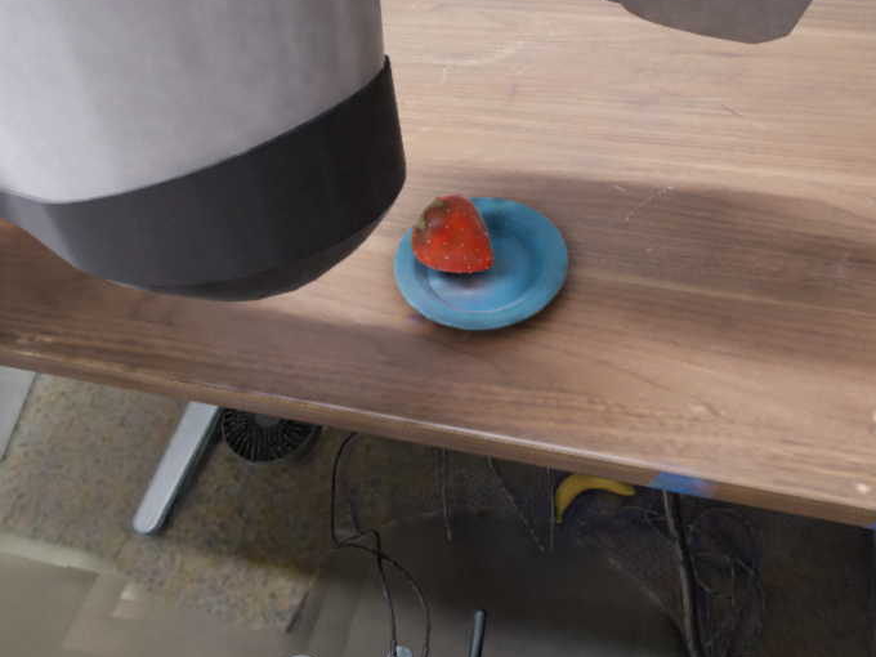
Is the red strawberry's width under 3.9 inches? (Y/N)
Y.
